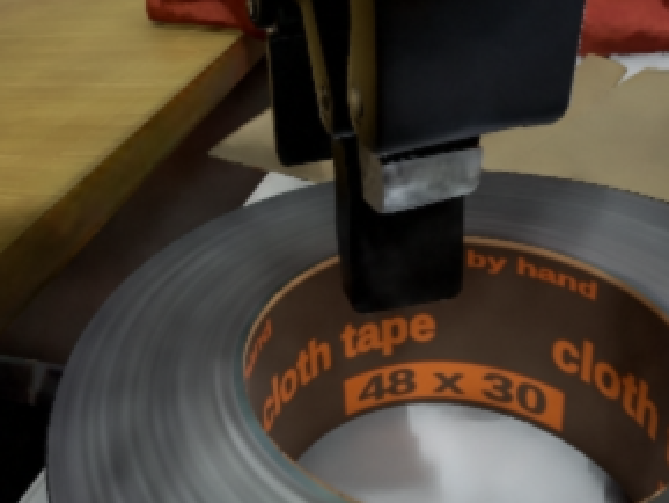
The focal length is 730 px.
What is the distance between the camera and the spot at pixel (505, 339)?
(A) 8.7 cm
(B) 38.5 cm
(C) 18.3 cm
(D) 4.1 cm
C
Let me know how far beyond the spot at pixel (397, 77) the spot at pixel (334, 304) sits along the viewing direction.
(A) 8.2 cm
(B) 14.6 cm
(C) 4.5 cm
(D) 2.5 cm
A
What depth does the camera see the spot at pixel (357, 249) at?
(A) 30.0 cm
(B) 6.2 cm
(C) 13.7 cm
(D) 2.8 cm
C
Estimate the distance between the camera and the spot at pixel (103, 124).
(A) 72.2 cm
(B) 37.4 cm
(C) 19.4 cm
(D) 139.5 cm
B
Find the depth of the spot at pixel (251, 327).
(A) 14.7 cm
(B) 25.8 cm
A
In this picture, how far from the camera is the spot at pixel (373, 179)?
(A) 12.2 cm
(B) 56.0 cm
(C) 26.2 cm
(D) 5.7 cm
A
